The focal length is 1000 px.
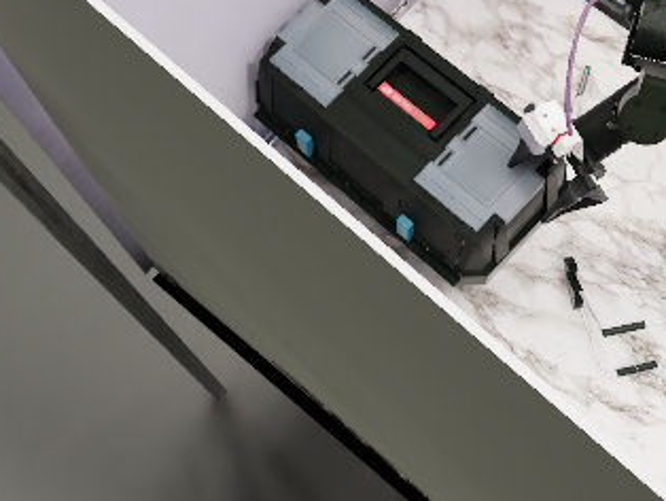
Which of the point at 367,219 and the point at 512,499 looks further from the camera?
the point at 367,219

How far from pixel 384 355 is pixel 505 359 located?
23.4 centimetres

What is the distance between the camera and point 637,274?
141.4 centimetres

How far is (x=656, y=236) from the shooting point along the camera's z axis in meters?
1.430

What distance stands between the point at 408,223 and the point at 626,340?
355 millimetres

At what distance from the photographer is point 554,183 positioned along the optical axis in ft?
4.206

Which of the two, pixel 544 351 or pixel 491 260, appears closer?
pixel 491 260

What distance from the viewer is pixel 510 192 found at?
1247mm

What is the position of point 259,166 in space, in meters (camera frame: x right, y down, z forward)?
(-0.038, -0.044, 0.527)

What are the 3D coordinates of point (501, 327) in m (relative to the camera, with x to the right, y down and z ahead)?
(0.236, 0.108, 1.404)

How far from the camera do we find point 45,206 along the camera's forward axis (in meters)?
1.152

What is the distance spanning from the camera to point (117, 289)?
1423mm

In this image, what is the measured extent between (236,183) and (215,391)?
5.134ft

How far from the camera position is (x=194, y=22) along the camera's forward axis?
1.198 metres

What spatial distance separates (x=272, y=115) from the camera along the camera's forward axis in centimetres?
140.3

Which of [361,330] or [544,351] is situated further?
[544,351]

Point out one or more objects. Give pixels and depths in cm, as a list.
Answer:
- black toolbox [446, 192]: 125.3 cm

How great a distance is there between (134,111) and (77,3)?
13.3 centimetres
